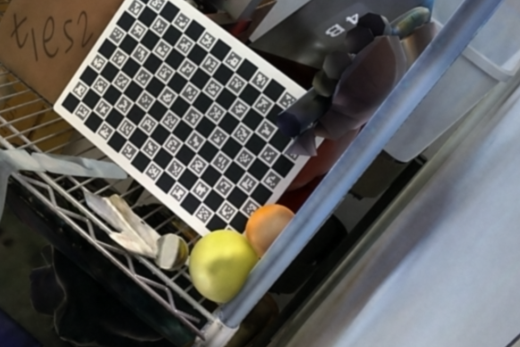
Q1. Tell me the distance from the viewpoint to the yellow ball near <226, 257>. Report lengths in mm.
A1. 856 millimeters

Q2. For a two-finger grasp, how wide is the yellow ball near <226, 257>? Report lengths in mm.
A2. 68 millimeters

